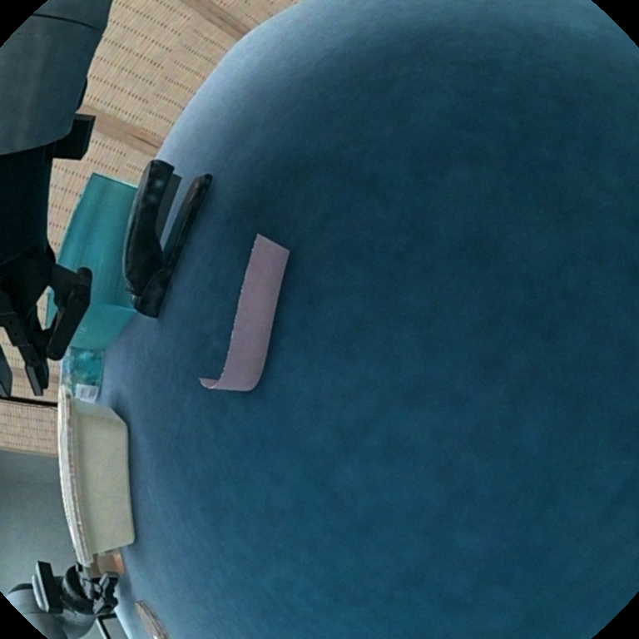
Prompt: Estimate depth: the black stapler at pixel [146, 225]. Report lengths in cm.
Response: about 17.2cm

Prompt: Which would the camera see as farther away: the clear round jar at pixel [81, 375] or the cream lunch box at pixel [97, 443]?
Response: the clear round jar

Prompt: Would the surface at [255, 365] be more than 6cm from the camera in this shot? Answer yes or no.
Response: yes

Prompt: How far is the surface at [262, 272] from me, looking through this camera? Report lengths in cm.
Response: about 11.0cm

